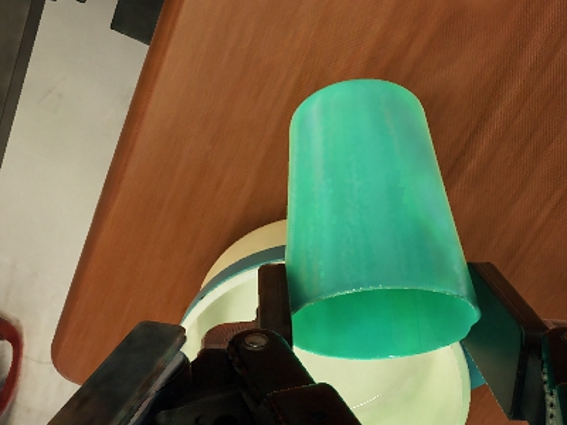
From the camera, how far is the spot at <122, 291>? 32 cm.
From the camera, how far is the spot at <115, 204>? 31 cm.
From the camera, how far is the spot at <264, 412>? 10 cm.
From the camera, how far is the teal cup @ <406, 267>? 14 cm.
